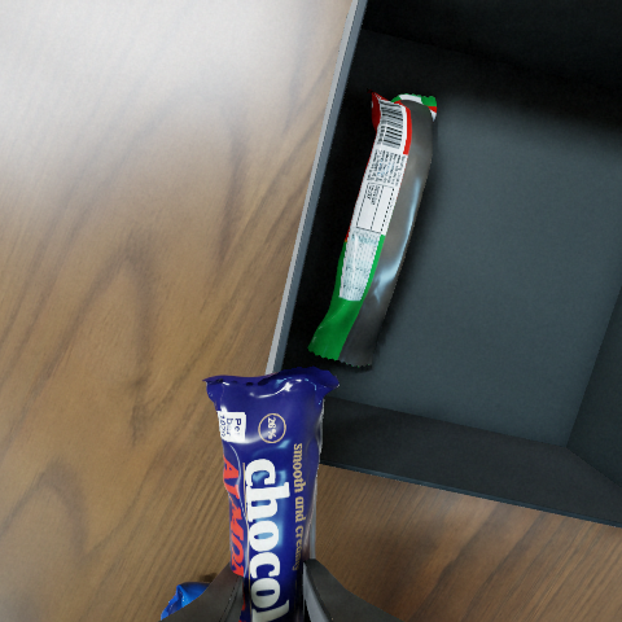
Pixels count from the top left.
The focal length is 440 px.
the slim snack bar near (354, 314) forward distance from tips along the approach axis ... 7.8 centimeters
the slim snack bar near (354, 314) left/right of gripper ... right
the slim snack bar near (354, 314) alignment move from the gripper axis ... 3.9 centimeters to the right, then 8.1 centimeters up
